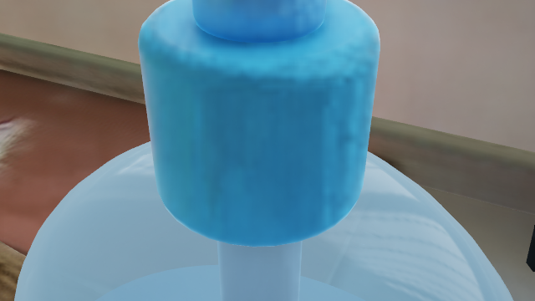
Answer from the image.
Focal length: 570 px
What's the approach distance from the fingertips to the point at (7, 290)?
Options: 111 mm | 61 mm | 201 mm
-> 201 mm
Q: lateral offset of the point at (304, 168) from the end effector's fingertips.
-> Right 7 mm
Say the move that gets the fingers lined up with the point at (7, 290).
Options: right 136 mm; up 165 mm | left 136 mm; down 165 mm | left 136 mm; up 165 mm | right 136 mm; down 165 mm
-> left 136 mm; down 165 mm
